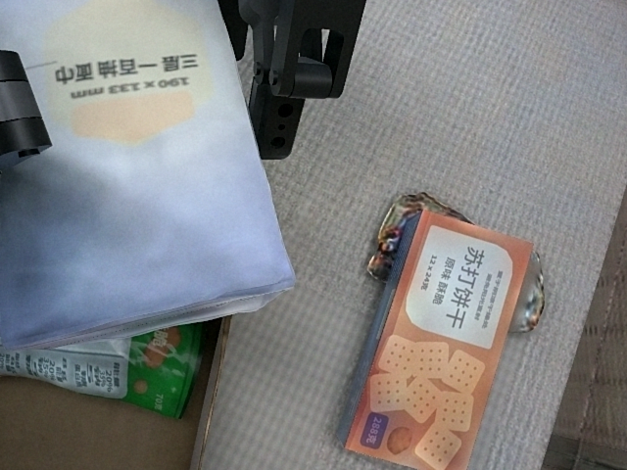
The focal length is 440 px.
Straight-line distance, the orange cookie box seen at (427,352) to the spot at pixel (424,132): 23.5 cm.
Straight-line distance, the spot at pixel (208,283) to the spot at pixel (309,178): 28.7 cm.
Straight-line distance, the spot at pixel (271,168) to the spot at pixel (613,399): 56.0 cm.
Straight-line distance, the spot at pixel (224,335) to the spot at pixel (503,301): 22.8 cm.
Comparing the orange cookie box seen at (427,352) with the spot at pixel (224,335), the object at greater depth is the orange cookie box seen at (427,352).
Judging by eye, the spot at pixel (613,399) is 59.6 cm from the camera.
